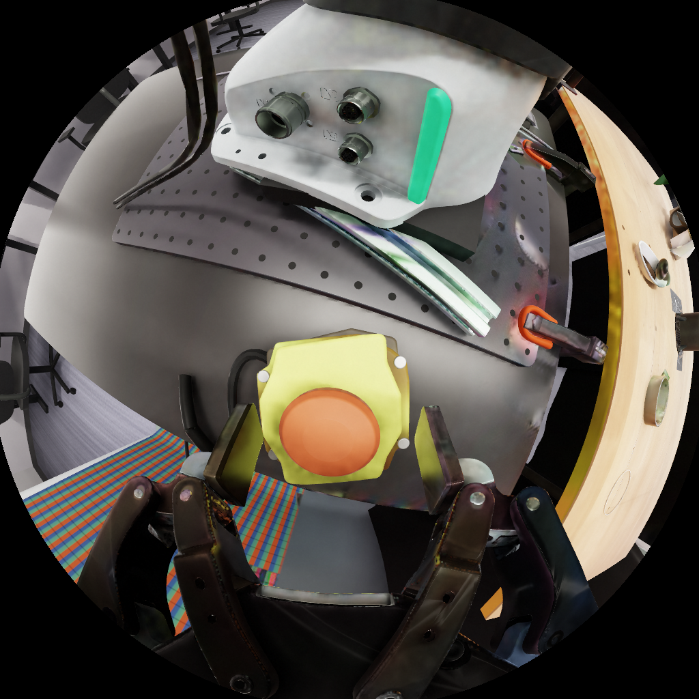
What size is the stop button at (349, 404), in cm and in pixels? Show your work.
Real size ~ 8.3 cm
Edges: (260, 413), (409, 399)
Size in pixels = sqrt((409 - 260)**2 + (413 - 399)**2) = 150 px
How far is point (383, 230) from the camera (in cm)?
15.3
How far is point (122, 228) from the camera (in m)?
0.17
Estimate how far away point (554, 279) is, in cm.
18.6
